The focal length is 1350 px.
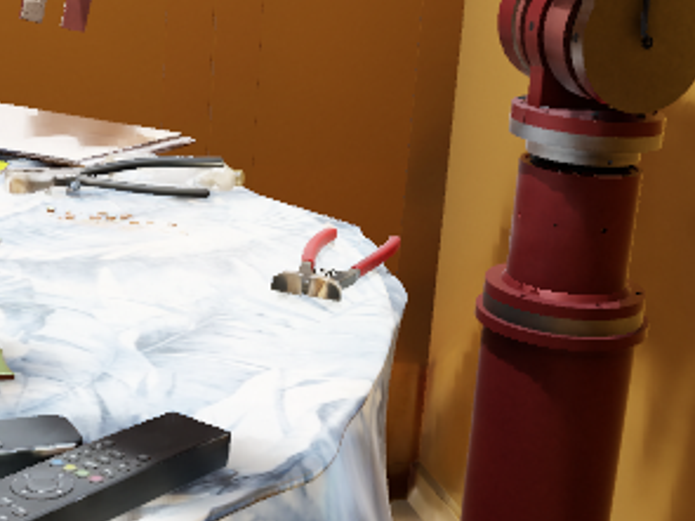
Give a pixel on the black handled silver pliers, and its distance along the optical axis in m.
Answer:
[24, 177], 1.186 m

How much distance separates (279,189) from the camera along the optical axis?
2.146m

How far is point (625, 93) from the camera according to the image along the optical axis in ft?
3.332

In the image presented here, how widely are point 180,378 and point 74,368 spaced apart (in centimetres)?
6.3

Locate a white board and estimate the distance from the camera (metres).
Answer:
(10, 123), 1.429 metres

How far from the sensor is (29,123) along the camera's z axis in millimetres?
1437

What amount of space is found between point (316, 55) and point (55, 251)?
1129 millimetres

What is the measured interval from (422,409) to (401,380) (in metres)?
0.070

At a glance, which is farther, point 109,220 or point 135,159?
point 135,159

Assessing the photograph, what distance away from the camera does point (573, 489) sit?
111.9 cm

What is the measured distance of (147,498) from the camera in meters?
0.631

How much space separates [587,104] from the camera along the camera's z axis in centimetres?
108.1

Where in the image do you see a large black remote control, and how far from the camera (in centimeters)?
(71, 491), 59.8 centimeters

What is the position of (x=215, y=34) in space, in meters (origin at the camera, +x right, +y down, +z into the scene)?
(-0.200, -0.343, 2.043)

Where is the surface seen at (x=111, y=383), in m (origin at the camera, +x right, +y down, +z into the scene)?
(-0.136, 0.071, 0.779)

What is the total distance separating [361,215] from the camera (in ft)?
7.223

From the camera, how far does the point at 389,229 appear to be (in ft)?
7.297

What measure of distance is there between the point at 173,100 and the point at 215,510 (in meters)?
1.475
